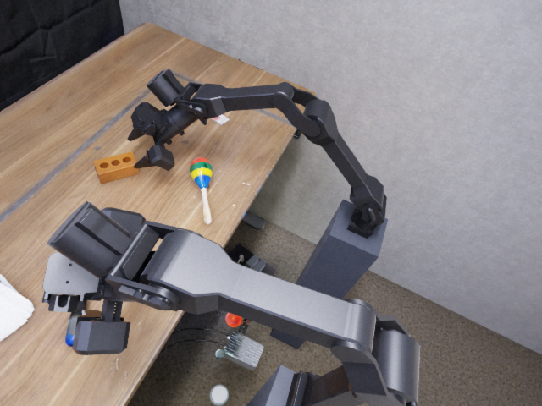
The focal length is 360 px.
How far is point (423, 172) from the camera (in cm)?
139.0
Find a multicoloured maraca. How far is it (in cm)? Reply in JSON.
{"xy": [203, 168], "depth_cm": 94.6}
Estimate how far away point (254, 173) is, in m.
1.045
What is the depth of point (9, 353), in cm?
66.5
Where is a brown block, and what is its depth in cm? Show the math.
Pixel: (118, 164)
Edge pixels: (113, 156), (119, 179)
Span in the image = sqrt((119 - 113)^2 + (179 - 156)^2) = 24 px
Physical span ≈ 6.0 cm
Distance from the camera = focal length * physical span / span in the image = 360 * 6.0 / 24 = 90.0 cm
